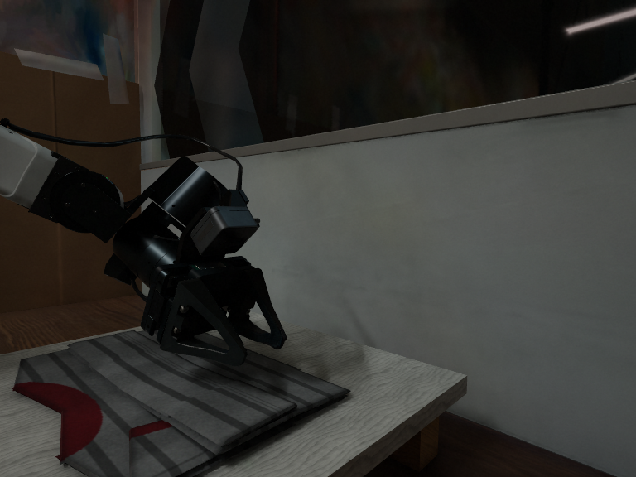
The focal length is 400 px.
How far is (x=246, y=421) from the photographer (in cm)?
29.2

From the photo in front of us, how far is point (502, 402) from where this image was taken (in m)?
0.476

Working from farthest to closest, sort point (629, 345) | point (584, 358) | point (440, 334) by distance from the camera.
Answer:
point (440, 334) > point (584, 358) > point (629, 345)

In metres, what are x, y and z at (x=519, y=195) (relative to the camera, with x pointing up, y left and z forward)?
(0.049, -0.226, 0.454)

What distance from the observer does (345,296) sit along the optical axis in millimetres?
639

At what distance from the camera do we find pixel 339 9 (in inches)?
26.33

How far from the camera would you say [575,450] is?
425mm

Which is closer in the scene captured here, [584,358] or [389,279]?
[584,358]

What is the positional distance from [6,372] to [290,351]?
293mm

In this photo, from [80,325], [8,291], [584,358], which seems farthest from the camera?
[8,291]

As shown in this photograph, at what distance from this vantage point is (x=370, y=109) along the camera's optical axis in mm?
634

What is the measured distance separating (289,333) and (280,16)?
59.6 centimetres

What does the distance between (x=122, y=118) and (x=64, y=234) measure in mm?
350

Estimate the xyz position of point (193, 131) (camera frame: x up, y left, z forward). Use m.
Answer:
(0.269, 0.312, 1.013)

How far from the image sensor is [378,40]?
619 mm

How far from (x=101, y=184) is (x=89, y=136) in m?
0.817

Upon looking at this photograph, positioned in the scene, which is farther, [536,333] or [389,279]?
[389,279]

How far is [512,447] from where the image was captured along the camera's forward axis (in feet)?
1.469

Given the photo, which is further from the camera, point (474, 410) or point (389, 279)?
point (389, 279)

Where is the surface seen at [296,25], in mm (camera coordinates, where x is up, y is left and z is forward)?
(391, 40, 742)

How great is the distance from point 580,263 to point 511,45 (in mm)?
270

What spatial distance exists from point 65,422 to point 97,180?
0.679 ft

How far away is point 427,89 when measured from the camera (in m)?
0.565
